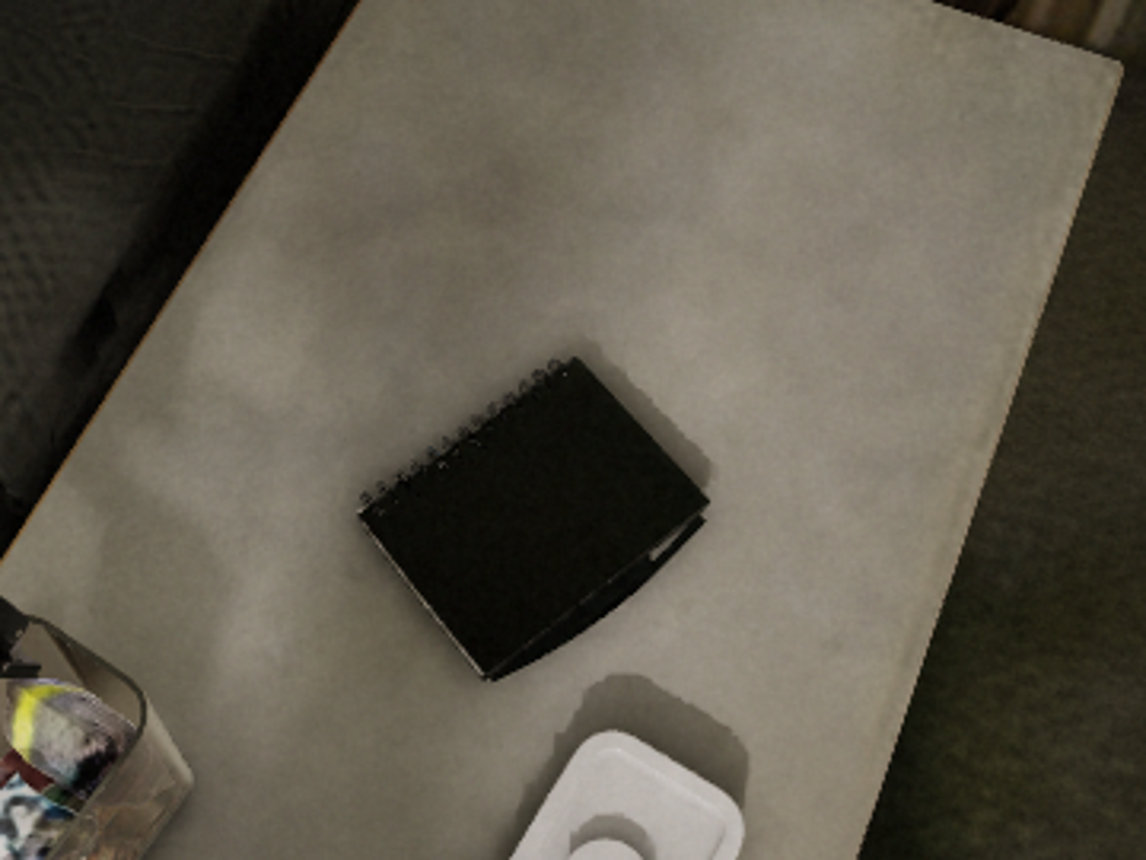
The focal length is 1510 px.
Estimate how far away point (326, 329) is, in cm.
103.5
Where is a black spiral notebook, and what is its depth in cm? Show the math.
Position in the image: (574, 536)
Opposite edges: (420, 602), (645, 433)
Size in pixels = sqrt((645 - 420)**2 + (602 - 433)**2) = 281 px
Actual size ~ 18.0 cm
Depth = focal length * actual size / size in pixels = 1510 * 18.0 / 281 = 96.7 cm
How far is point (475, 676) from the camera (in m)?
0.92
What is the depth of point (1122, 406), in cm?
148.8
